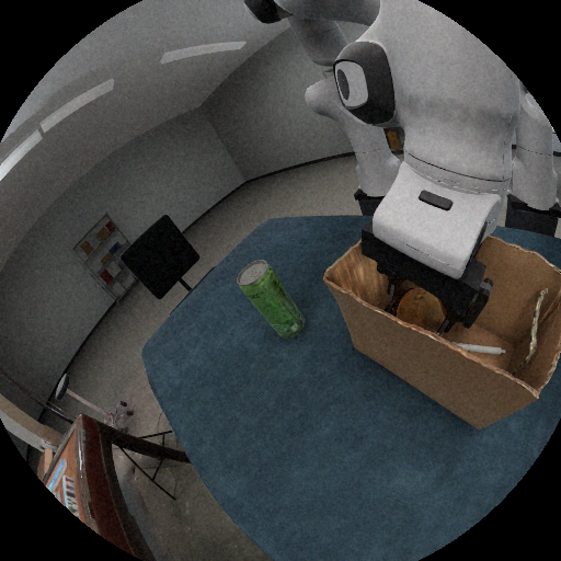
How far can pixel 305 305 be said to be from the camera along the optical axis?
1.401 feet

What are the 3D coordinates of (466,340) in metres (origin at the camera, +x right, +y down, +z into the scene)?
(0.259, 0.083, 0.213)

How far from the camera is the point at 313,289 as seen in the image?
0.447 m

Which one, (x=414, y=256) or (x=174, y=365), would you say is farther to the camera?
(x=174, y=365)

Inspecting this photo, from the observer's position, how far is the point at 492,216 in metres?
0.084

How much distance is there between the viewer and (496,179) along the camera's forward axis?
0.231 ft

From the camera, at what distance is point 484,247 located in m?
0.151

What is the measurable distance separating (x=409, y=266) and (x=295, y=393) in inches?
10.20

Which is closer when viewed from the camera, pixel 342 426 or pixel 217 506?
pixel 342 426

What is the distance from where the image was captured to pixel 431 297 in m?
0.230

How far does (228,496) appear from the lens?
0.648 feet

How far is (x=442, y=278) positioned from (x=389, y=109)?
0.121 metres

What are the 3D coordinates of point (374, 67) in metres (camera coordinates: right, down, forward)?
(0.063, -0.142, 0.083)

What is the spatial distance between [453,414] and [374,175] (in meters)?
0.610

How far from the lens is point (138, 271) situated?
1171 mm

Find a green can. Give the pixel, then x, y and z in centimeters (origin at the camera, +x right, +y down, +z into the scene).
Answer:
[265,288], at (-2.1, 1.2, 30.6)

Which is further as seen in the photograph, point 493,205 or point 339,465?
point 339,465

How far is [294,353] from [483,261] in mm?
315
